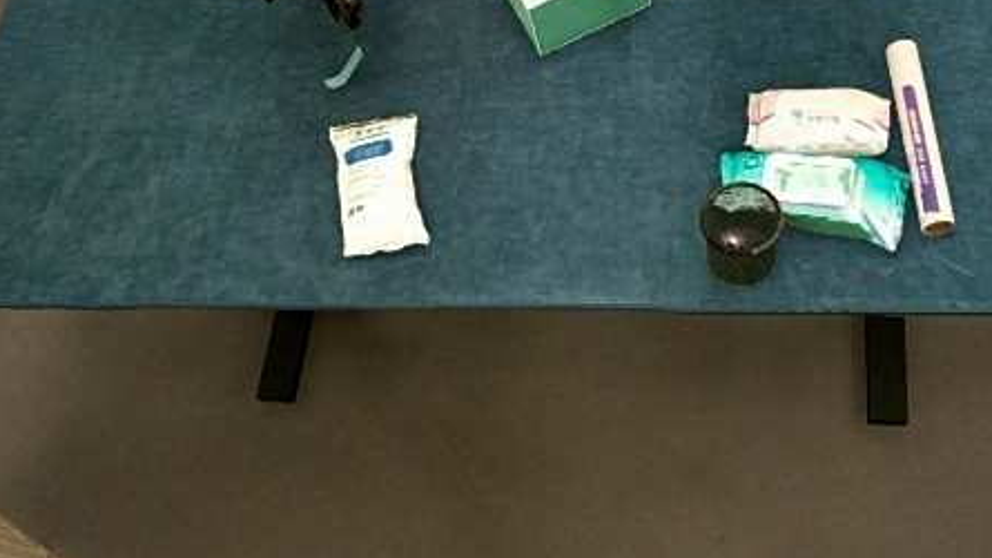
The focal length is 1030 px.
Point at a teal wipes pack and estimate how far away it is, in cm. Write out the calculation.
Position in the image: (863, 190)
Edge pixels: (720, 164), (902, 210)
Span in pixels = √((902 − 720)² + (210 − 164)²) = 188 px
True span ≈ 22.1 cm
Depth = focal length × true span / span in pixels = 1030 × 22.1 / 188 = 121.1 cm
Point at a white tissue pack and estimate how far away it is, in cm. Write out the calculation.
Position in the image: (373, 148)
Edge pixels: (339, 189), (412, 181)
Span in pixels = √((412 − 339)² + (189 − 181)²) = 73 px
True span ≈ 9.4 cm
Depth = focal length × true span / span in pixels = 1030 × 9.4 / 73 = 132.6 cm
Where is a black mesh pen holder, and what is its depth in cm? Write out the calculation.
Position in the image: (743, 208)
Edge pixels: (742, 181), (742, 287)
Span in pixels = 287 − 181 = 106 px
True span ≈ 12.5 cm
Depth = focal length × true span / span in pixels = 1030 × 12.5 / 106 = 121.5 cm
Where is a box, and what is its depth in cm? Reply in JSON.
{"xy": [549, 3], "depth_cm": 129.6}
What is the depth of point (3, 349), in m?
2.139
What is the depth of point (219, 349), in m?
2.080
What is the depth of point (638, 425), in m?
1.912
